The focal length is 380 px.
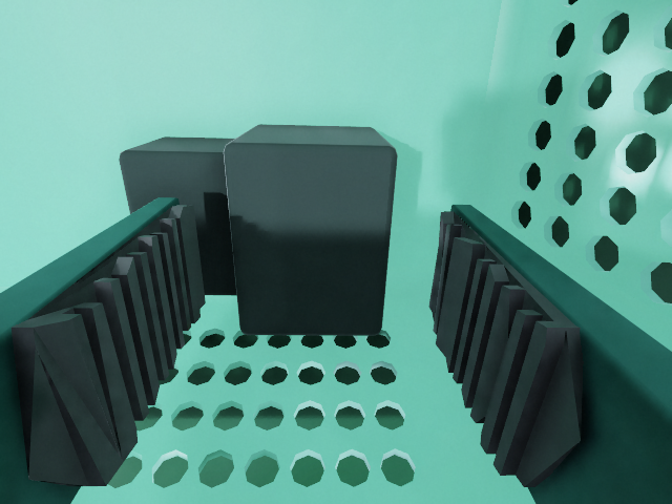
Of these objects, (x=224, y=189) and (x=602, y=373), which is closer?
(x=602, y=373)

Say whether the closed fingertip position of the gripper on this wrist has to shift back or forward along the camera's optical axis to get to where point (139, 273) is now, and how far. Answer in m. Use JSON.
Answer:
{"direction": "back", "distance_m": 0.028}

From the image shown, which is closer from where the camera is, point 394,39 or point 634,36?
point 634,36

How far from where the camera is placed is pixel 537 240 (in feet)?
0.317

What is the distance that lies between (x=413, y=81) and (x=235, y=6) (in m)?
0.050

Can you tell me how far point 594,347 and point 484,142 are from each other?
0.286ft

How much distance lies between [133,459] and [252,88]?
16.3cm

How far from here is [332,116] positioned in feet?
0.354

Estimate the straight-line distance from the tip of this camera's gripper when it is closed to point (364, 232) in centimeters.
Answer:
1.2

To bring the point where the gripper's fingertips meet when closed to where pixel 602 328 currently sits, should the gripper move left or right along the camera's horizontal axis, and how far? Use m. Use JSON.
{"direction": "right", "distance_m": 0.032}

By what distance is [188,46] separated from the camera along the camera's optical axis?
0.100 m

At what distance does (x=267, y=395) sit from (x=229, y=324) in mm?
30

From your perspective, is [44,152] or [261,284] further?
[44,152]

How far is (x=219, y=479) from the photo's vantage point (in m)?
0.173

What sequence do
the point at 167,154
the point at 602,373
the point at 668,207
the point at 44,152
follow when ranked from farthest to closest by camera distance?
1. the point at 44,152
2. the point at 167,154
3. the point at 668,207
4. the point at 602,373

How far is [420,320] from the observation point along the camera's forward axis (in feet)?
0.401

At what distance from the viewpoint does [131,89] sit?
4.08 inches

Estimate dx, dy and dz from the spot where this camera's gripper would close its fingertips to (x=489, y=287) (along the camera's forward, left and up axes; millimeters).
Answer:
(-29, -25, -4)

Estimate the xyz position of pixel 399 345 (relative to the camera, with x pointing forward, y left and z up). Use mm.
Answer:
(115, -19, -29)

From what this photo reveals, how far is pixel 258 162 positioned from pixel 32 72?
77 millimetres

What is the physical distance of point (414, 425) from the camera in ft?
0.308

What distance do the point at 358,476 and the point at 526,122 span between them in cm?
16.2

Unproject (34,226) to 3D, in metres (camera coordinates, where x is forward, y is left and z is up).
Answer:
(0.119, 0.095, 0.008)

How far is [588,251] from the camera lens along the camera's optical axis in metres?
0.083

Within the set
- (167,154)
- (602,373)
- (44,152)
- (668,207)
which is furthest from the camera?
(44,152)

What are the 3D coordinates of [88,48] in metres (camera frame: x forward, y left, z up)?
(0.099, 0.065, 0.053)

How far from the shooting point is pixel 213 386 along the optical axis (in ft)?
0.333
